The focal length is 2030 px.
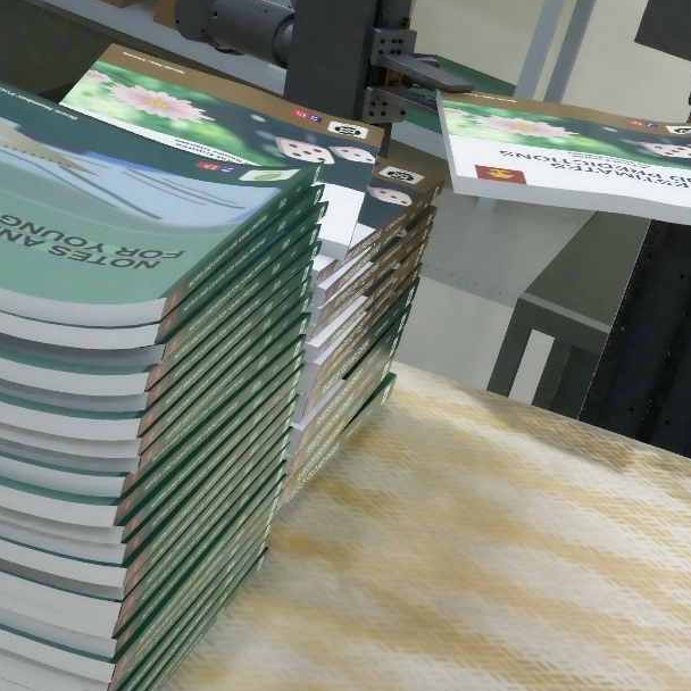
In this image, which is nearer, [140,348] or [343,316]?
[140,348]

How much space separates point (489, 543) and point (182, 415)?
41.9 centimetres

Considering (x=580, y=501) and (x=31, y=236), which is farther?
(x=580, y=501)

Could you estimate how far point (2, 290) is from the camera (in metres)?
0.948

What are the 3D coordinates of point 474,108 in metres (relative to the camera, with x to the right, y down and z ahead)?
(0.092, -0.168, 1.442)

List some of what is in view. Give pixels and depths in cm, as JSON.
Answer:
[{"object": "schoolbook", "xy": [9, 674], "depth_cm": 100.6}]

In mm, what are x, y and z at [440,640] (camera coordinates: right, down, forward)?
(58, 179, 1234)

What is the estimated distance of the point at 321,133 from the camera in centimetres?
145.1

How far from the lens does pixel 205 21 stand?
1.684 metres

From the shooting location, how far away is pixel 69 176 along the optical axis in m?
1.101

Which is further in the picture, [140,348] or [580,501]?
[580,501]

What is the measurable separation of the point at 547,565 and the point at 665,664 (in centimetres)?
11.5

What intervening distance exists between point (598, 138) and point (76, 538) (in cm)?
58.4

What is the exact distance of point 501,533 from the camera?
138.4 centimetres

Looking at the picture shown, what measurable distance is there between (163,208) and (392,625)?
1.020 ft

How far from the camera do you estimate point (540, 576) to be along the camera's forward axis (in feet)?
4.407

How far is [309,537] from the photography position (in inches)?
51.37

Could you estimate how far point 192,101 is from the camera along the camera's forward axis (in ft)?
4.679
